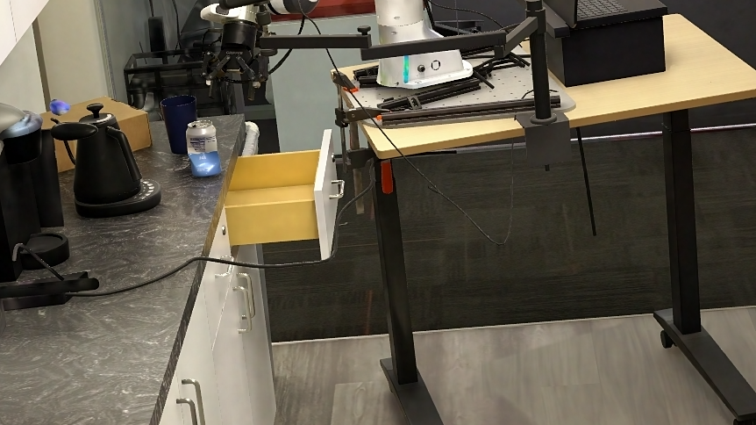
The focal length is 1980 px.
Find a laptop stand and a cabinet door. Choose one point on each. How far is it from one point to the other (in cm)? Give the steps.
Laptop stand: pixel (594, 46), depth: about 453.2 cm
Cabinet door: pixel (227, 330), depth: about 421.7 cm
Gap in the image plane: about 104.8 cm
Depth gap = 453.2 - 421.7 = 31.5 cm
Total distance = sqrt(gap in the image plane^2 + depth gap^2) = sqrt(104.8^2 + 31.5^2) = 109.4 cm
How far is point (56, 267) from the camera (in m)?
3.886
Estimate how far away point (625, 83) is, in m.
4.533
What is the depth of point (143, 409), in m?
3.222
